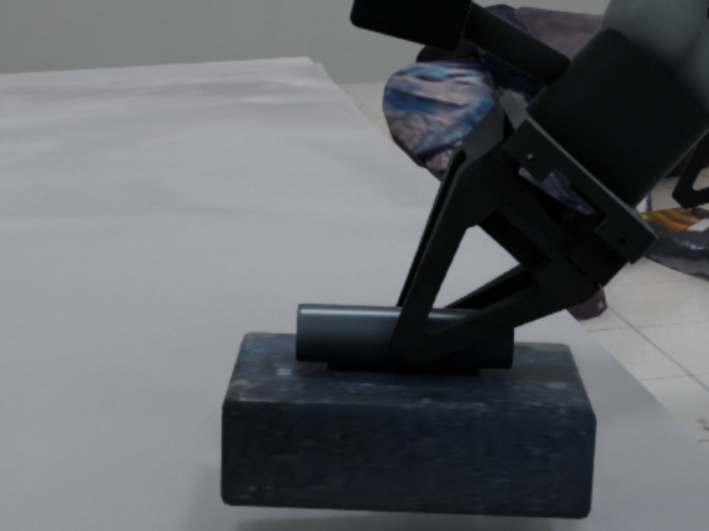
What is the depth separation between the spot at (x=510, y=368) and the spot at (x=99, y=260), the farther of the two?
56.9 cm
Range to the spot at (x=551, y=226)?
64.1 cm
What depth does the camera see the spot at (x=705, y=491) at?
75.5 cm
From where this photo was taken, how far away is the spot at (x=474, y=393)?
66.3 cm
what depth is the spot at (x=101, y=516) at
75.6 cm
Depth estimate for the spot at (x=209, y=264), please.
122.5 cm
Not the pixel distance, the real one: how far is the spot at (x=474, y=393) from the spot at (x=101, y=516)?
19.0 cm
